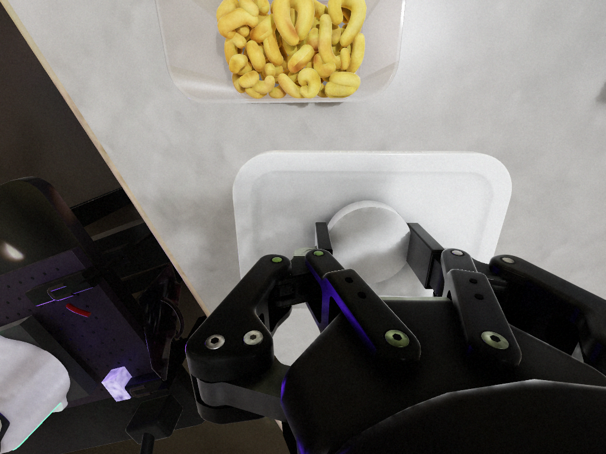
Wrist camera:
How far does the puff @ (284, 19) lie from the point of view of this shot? 25 centimetres
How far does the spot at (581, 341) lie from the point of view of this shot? 9 centimetres
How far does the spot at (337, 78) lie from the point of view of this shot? 28 centimetres
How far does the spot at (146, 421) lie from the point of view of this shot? 52 centimetres
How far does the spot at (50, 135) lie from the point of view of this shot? 111 centimetres
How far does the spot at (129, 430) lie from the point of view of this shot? 52 centimetres
